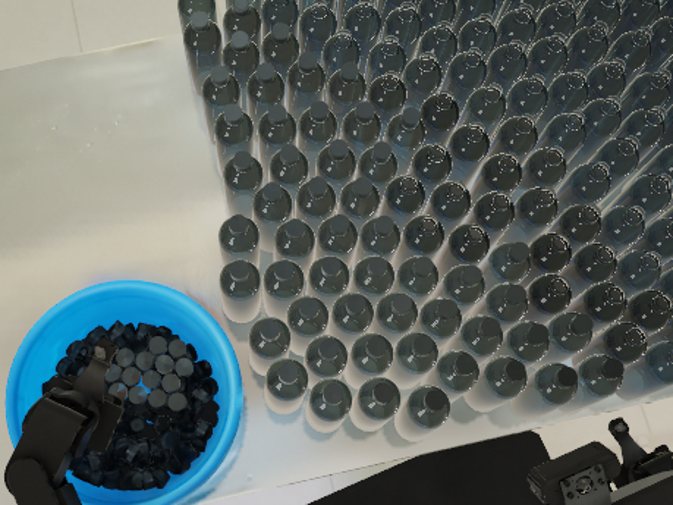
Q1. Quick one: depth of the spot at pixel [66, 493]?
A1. about 1.13 metres

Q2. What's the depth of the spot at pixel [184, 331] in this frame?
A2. about 1.50 metres

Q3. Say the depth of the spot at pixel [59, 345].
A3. about 1.45 metres

